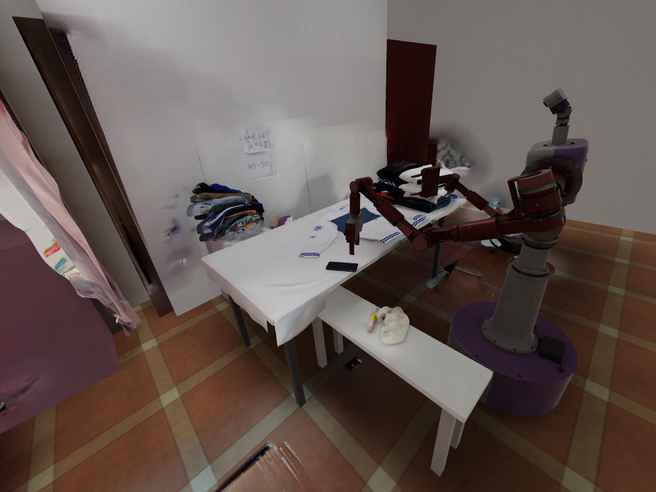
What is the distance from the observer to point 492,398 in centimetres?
131.3

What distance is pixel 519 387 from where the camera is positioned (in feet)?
3.982

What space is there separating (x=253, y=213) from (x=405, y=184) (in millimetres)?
1183

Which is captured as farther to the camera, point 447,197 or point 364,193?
point 447,197

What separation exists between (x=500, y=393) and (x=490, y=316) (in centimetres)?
41.7

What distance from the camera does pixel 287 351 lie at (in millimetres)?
1287

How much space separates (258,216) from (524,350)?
186.3 cm

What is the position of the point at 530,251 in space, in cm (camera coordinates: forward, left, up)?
(115.5, -87.7, -2.4)

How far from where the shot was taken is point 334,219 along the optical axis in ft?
6.339

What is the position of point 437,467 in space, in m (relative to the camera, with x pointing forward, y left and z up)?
(1.146, -0.473, -0.955)

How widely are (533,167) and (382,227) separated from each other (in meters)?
0.889

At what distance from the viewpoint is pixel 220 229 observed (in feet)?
6.223

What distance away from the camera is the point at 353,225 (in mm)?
1142

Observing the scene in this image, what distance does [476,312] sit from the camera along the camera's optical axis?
5.201 feet

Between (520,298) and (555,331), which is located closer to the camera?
(520,298)

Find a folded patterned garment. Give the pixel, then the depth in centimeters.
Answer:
[254,217], 205.2 centimeters

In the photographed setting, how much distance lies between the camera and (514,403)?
4.155 ft

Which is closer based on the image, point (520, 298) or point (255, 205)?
point (520, 298)
